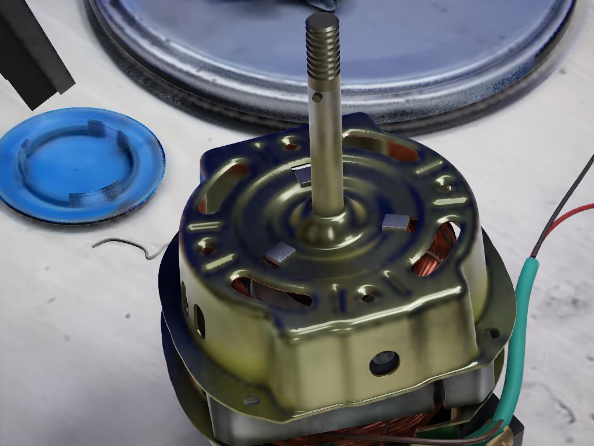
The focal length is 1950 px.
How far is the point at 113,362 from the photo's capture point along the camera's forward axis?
61.5 cm

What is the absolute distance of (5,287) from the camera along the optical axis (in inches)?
25.12

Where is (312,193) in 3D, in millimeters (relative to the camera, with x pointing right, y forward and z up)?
(4, 507, 8)

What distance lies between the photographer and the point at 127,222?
2.174ft

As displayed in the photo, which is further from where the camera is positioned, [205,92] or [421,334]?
[205,92]

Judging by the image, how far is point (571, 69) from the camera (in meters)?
0.730

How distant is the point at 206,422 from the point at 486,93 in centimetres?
23.1

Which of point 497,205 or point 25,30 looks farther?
point 497,205

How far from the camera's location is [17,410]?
599mm

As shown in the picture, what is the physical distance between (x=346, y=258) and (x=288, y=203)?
29mm

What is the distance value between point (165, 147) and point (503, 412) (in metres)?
0.209

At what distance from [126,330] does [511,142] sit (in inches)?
6.42

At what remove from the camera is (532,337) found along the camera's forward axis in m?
0.627

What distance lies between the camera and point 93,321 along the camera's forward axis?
0.628 m

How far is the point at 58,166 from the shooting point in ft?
2.230

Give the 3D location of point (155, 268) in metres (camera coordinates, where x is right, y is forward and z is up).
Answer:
(-0.047, 0.647, -0.015)

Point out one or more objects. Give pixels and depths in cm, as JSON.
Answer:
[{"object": "blue round cap", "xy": [90, 157], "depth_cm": 68.4}]
